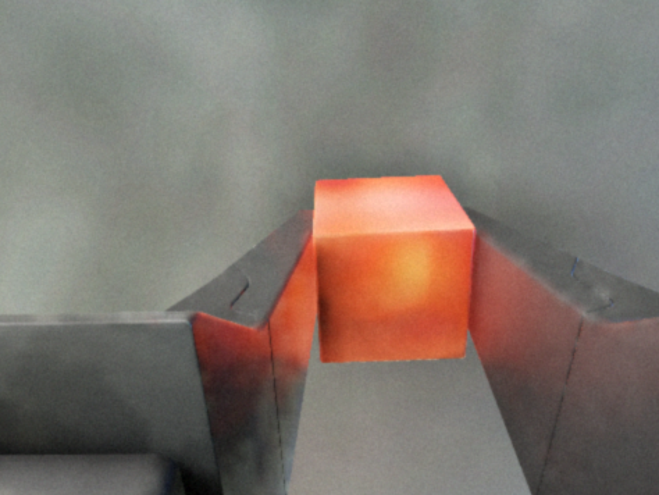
<question>Measure how far the spot at (143, 307) and the red block seen at (403, 255) are from each other. [centimeters]</question>
<answer>From the spot at (143, 307) to the red block seen at (403, 255) it is 10.1 centimetres.</answer>
<question>How far into the scene is the red block seen at (403, 255), counting from the camera in centimeters?</question>
<answer>The depth at the red block seen at (403, 255) is 9.0 centimetres.</answer>
<question>How far apart are the spot at (480, 31) and the spot at (384, 39) in real space, point to point in centimeters?</question>
<answer>Going straight from the spot at (480, 31) to the spot at (384, 39) covers 2.4 centimetres.</answer>
